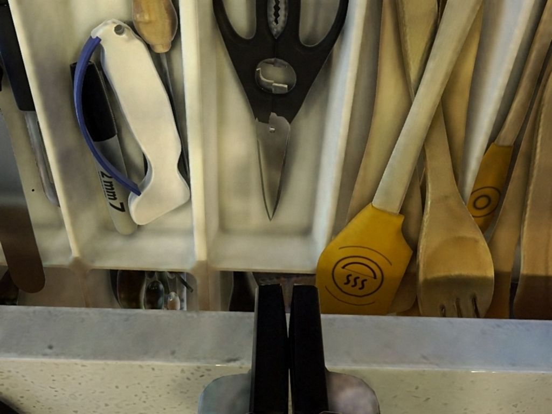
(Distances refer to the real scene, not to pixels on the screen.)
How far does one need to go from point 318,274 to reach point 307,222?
5.2 cm

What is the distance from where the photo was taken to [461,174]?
0.314 meters

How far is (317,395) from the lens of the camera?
9.8 centimetres

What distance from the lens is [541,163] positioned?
12.03 inches

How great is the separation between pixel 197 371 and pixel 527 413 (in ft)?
0.634

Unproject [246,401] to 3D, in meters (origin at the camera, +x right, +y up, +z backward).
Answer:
(-0.006, -0.043, -0.099)

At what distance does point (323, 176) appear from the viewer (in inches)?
13.12

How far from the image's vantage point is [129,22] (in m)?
0.294

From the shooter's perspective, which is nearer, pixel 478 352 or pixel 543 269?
pixel 478 352

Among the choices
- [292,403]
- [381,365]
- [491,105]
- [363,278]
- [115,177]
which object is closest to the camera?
[292,403]

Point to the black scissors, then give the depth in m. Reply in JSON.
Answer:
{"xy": [248, 52], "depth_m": 0.291}

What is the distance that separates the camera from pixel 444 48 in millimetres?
266

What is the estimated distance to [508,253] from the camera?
0.339m

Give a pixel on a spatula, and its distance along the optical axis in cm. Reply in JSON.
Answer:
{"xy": [344, 276], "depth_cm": 33.7}

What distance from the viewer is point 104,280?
39.0cm

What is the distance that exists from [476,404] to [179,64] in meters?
0.282

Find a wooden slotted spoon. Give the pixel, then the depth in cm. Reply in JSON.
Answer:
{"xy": [446, 217], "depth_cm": 31.2}

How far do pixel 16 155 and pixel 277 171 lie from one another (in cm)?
20.0

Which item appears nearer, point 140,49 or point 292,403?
point 292,403

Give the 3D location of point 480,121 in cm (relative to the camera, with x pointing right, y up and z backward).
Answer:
(13.1, 5.5, -29.0)
